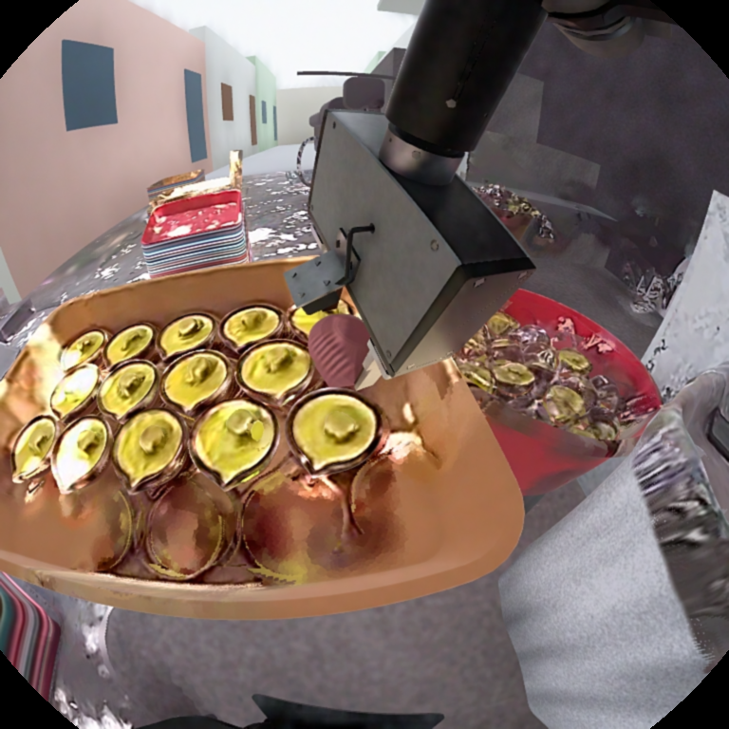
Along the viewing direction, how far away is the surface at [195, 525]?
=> 180 millimeters
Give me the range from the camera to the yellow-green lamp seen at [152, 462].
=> 186 millimeters
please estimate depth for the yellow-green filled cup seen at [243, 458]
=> 198 millimeters
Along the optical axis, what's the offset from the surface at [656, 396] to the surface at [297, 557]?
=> -163 millimeters
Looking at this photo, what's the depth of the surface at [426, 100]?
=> 86 millimeters
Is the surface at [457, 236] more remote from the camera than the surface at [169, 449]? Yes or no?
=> no
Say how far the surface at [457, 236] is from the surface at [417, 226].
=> 16 millimeters
